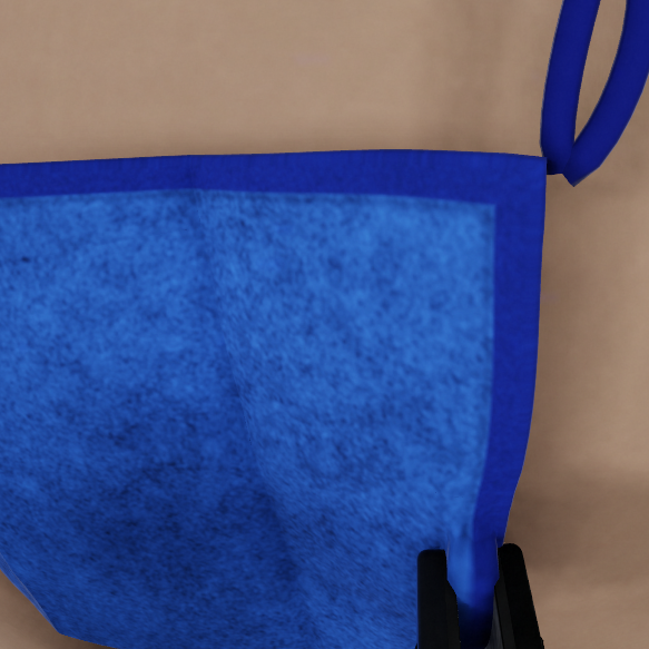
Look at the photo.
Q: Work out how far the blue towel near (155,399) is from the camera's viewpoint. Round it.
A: 0.11 metres
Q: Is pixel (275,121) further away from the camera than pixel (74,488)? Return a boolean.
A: False
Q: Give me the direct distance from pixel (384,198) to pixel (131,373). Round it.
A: 0.07 metres
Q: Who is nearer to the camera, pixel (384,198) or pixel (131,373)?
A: Pixel (384,198)
